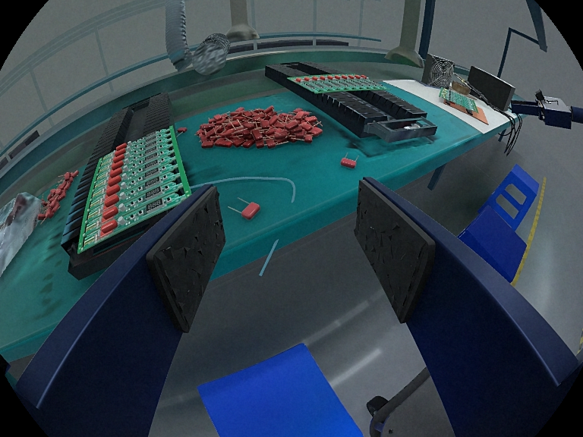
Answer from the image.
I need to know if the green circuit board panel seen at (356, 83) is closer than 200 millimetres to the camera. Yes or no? no
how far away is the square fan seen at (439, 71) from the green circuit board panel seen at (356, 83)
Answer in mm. roughly 459 millimetres
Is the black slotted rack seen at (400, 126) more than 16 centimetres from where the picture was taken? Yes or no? yes
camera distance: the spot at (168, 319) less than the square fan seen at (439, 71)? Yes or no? yes
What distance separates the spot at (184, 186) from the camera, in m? roughly 0.170 metres
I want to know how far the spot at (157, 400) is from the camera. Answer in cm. roughly 3.1 centimetres
